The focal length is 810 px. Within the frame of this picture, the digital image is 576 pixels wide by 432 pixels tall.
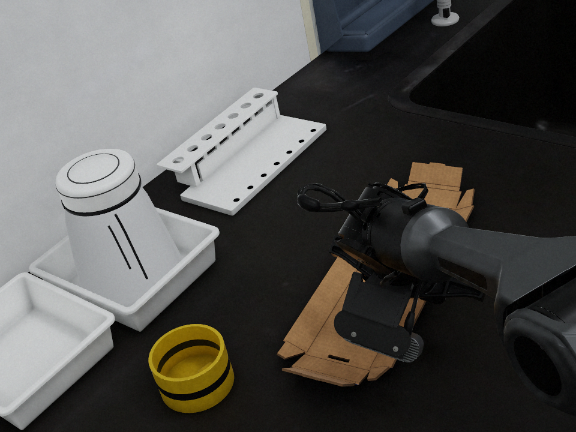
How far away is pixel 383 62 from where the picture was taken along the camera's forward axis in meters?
1.411

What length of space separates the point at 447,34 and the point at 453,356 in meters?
0.778

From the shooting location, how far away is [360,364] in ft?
2.807

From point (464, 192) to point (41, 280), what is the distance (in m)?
0.556

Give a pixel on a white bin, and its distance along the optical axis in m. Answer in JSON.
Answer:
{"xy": [21, 323], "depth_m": 1.009}

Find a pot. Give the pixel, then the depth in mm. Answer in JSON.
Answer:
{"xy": [179, 374], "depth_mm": 887}

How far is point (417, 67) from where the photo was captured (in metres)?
1.375

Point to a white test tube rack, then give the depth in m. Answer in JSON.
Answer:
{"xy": [223, 176], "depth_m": 1.189}

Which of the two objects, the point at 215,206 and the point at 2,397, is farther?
the point at 215,206

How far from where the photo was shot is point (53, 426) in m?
0.865

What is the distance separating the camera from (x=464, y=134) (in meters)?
1.181

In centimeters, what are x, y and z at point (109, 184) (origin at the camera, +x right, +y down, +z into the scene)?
(-20.3, -3.6, 91.5)

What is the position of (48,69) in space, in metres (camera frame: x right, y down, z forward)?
(-0.311, -0.189, 1.040)

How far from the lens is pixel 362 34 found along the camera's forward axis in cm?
143.8

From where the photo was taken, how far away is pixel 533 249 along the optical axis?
19.53 inches

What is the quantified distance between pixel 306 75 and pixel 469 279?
0.939m

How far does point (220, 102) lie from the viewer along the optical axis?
4.289 ft

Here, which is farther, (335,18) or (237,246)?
(335,18)

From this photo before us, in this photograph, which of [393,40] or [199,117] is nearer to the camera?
[199,117]

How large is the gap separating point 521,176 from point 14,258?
0.686 m

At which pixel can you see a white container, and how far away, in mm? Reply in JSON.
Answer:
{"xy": [89, 174], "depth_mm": 938}
